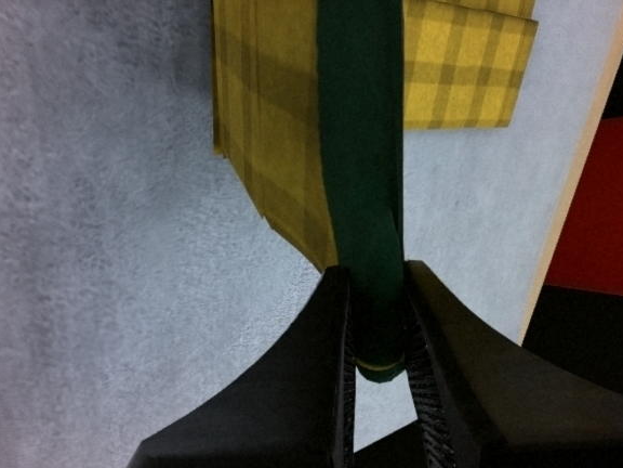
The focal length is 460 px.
3D dist point 214,121 to point 116,287 = 0.118 m.
farther from viewpoint point 427,217 vs point 74,249 = Point 427,217.
3D distance between point 427,217 and point 353,207 = 0.305 m.
camera range to point 412,290 = 0.092 m.
point 116,287 camera range = 0.274 m.
point 214,121 distance to camera = 0.223 m.
